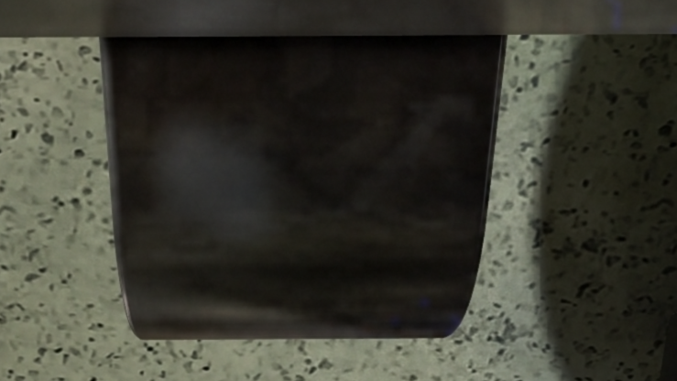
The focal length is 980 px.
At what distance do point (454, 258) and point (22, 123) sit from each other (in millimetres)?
282

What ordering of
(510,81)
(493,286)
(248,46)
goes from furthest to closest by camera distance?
(493,286) → (510,81) → (248,46)

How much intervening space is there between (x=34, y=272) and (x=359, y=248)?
302 millimetres

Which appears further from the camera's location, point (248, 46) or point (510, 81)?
point (510, 81)

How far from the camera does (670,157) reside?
0.36 m

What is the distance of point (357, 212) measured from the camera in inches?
3.08

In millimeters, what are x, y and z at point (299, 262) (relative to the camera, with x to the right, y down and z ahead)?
(-3, 6, 80)

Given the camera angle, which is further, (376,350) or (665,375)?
(376,350)

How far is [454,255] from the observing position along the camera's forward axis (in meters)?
0.08

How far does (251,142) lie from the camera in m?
0.07

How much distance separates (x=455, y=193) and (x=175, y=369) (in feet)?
1.04

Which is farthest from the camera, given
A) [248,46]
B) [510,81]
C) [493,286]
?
[493,286]

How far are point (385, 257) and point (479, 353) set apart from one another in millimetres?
316

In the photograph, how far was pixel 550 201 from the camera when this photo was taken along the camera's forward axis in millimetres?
363

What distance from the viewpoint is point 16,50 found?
1.065 feet

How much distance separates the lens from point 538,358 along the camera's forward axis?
1.278 ft

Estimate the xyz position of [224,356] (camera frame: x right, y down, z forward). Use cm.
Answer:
(-4.4, 6.5, 37.8)

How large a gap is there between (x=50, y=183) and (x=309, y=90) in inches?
11.39

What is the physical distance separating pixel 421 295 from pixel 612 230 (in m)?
0.30

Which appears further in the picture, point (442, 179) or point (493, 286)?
point (493, 286)

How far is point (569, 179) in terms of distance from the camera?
0.36 m

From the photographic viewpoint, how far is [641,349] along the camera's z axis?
0.39 meters

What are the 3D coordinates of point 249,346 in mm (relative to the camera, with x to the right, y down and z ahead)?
(-35, 61, 378)
